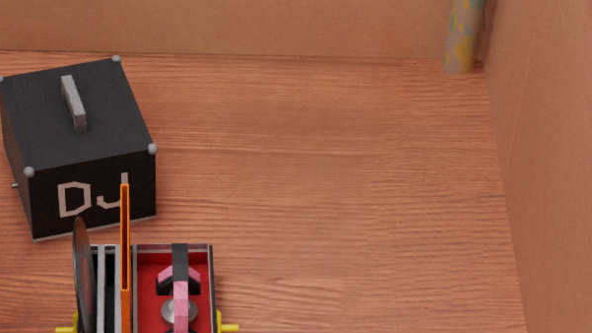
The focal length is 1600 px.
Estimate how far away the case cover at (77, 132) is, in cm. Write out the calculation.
True size ≈ 19.1 cm
Endpoints: (65, 66), (96, 230)
Size in pixels = √((96 - 65)² + (230 - 66)²) = 167 px
Distance = focal length × true size / size in pixels = 1600 × 19.1 / 167 = 183.0 cm
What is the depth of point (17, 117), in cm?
174.8
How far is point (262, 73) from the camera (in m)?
1.973
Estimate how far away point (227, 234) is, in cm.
178.1
